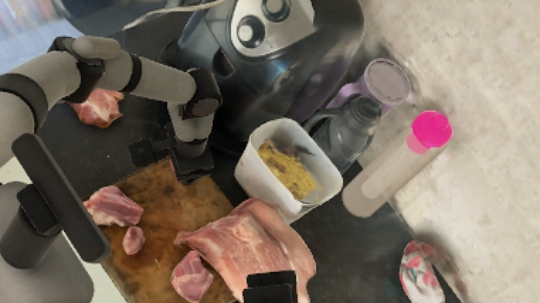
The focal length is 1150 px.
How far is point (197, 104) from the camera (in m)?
1.881
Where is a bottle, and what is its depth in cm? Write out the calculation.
Location: (376, 174)
Endpoints: (378, 155), (405, 183)
Apparent size = √((405 − 378)² + (183 − 155)²) = 39 px
Actual size ≈ 7.4 cm
Depth = focal length × actual size / apparent size = 1150 × 7.4 / 39 = 218.2 cm
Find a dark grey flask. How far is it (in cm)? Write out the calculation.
Location: (346, 147)
Endpoints: (323, 109), (365, 151)
Apparent size = √((365 − 323)² + (151 − 109)²) = 59 px
Actual size ≈ 11.3 cm
Depth = focal length × actual size / apparent size = 1150 × 11.3 / 59 = 220.3 cm
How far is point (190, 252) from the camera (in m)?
2.020
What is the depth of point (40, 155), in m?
1.367
